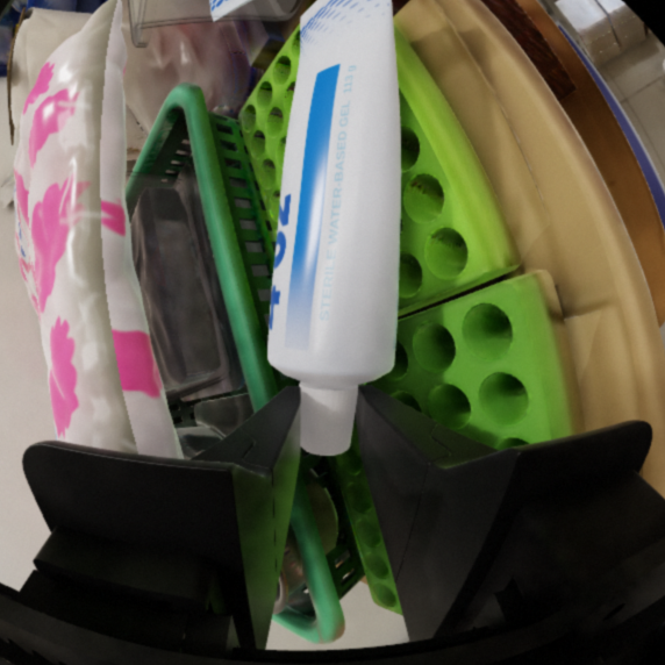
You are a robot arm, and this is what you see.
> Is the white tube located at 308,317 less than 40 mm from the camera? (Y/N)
N
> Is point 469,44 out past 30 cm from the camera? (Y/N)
N
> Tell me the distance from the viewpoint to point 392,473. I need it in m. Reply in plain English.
The z-distance from the camera to point 392,473 is 0.078 m.
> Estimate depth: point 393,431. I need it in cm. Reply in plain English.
From where the picture was taken, point 393,431 is about 7.7 cm away.
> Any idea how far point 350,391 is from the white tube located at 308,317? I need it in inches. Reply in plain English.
From point 350,391 to the white tube located at 308,317 it is 1.0 in.
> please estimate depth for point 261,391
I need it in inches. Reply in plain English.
Point 261,391 has a depth from the camera of 5.6 in.
